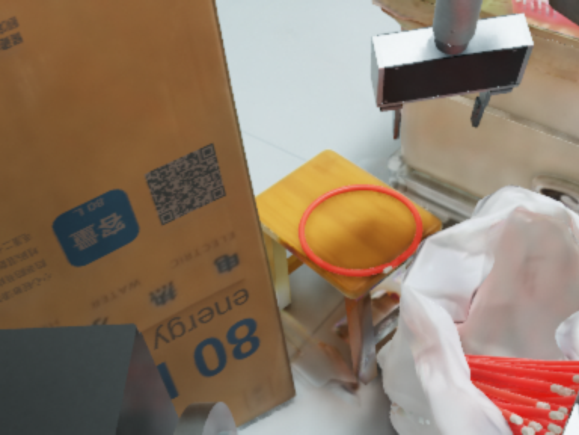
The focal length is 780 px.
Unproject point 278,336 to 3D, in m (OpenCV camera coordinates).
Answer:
(-0.016, 0.162, 1.075)

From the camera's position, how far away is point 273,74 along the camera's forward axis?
1774mm

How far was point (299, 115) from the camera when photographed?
5.454 ft

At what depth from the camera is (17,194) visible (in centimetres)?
72.2

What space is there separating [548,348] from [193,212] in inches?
20.67

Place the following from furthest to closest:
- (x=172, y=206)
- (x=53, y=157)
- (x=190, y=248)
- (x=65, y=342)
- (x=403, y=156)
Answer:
(x=403, y=156) → (x=190, y=248) → (x=172, y=206) → (x=53, y=157) → (x=65, y=342)

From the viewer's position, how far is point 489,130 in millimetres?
1140

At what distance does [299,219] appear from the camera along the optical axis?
3.677ft

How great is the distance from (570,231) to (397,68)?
0.29m

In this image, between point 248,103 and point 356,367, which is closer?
point 356,367

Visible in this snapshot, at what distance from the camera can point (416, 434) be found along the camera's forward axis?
1.00 metres

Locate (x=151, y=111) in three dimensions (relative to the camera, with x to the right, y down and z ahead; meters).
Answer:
(-0.131, -0.101, 0.744)

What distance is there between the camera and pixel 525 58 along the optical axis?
828mm

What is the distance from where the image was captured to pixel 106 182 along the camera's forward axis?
2.517 feet

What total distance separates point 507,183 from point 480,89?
1.117 feet

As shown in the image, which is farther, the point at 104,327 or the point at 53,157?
the point at 53,157

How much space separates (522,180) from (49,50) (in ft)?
2.45
